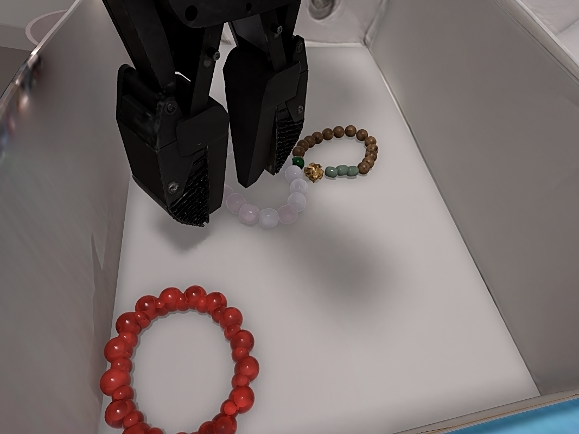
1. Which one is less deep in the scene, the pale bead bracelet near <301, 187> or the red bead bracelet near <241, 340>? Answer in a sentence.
That's the red bead bracelet.
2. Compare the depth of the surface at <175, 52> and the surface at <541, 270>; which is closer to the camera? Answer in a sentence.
Pretty sure it's the surface at <175, 52>.
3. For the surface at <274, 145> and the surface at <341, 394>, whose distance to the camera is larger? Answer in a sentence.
The surface at <274, 145> is deeper.
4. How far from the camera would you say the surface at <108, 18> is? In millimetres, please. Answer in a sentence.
The surface at <108, 18> sits about 203 mm away.
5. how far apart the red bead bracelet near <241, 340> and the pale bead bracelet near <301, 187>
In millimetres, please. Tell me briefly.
Around 106 mm.
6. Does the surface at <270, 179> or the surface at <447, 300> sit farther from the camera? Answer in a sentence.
That would be the surface at <270, 179>.
